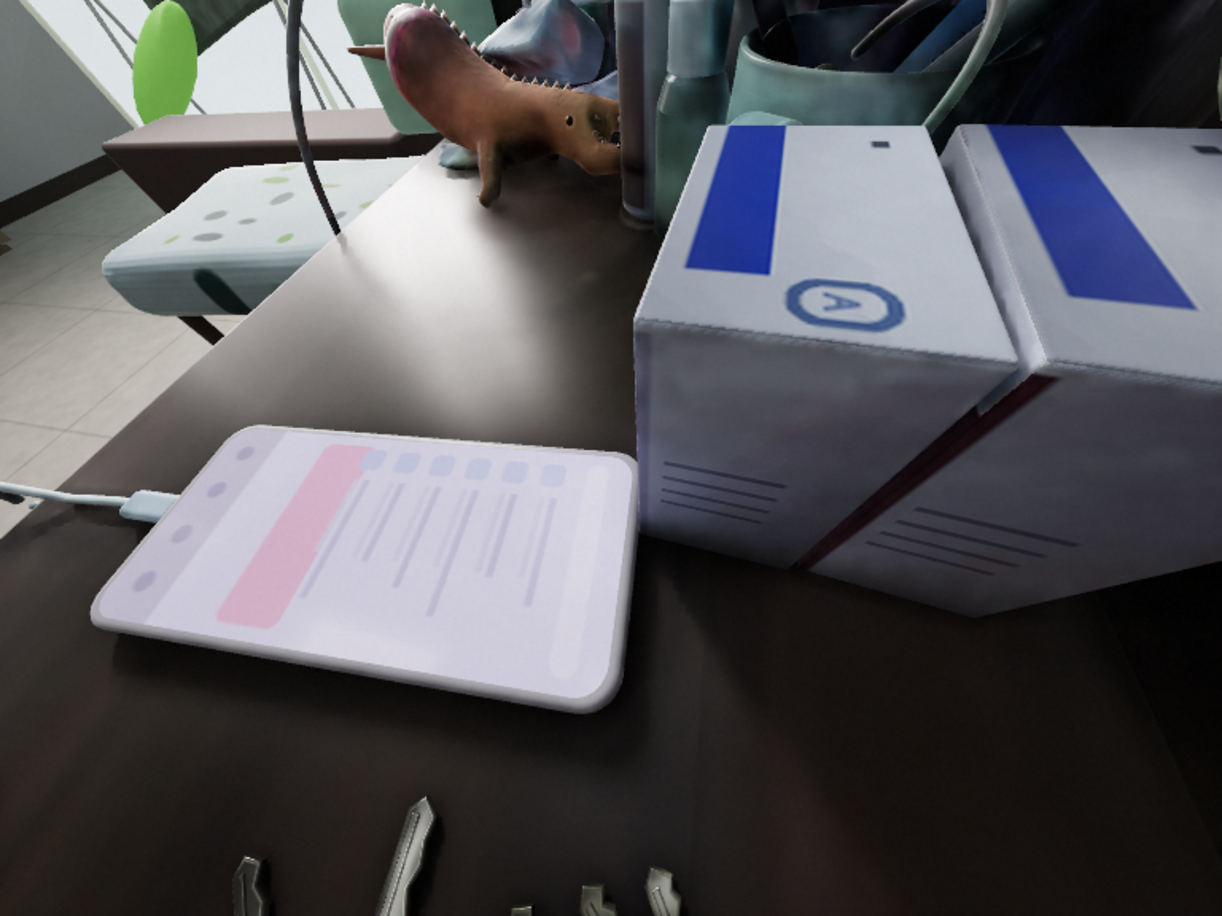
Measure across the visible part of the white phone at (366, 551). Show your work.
Real size: about 7.7 cm
Endpoints: (353, 673), (379, 434)
Size in the image = sqrt((379 - 353)^2 + (673 - 434)^2) = 240 px
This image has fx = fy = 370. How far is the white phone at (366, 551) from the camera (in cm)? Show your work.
Distance = focal length * real size / size in the image = 370 * 7.7 / 240 = 11.9 cm
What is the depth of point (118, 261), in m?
0.724
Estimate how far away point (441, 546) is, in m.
0.111
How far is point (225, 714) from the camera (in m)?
0.099
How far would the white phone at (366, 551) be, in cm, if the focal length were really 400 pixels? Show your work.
Distance = focal length * real size / size in the image = 400 * 7.7 / 240 = 12.8 cm
